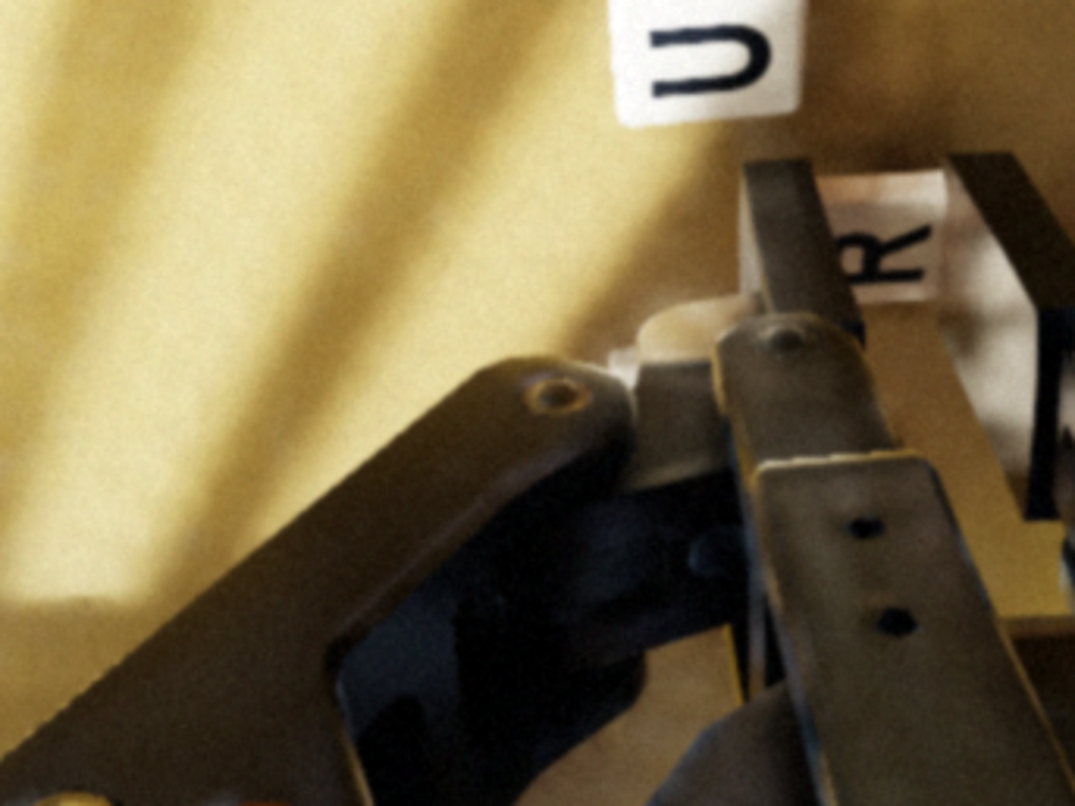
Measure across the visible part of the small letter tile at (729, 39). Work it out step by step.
Actual size ≈ 1.9 cm
Endpoints: (611, 50), (805, 33)
Size in the image = √((805 - 611)² + (50 - 33)²) = 195 px
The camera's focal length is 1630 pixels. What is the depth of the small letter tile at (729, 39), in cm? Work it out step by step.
Depth = focal length · actual size / size in the image = 1630 · 1.9 / 195 = 15.9 cm
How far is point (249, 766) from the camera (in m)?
0.087
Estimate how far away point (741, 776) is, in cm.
9.0
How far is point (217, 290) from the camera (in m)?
0.184
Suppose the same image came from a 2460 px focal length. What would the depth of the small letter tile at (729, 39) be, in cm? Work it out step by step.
Depth = focal length · actual size / size in the image = 2460 · 1.9 / 195 = 24.0 cm
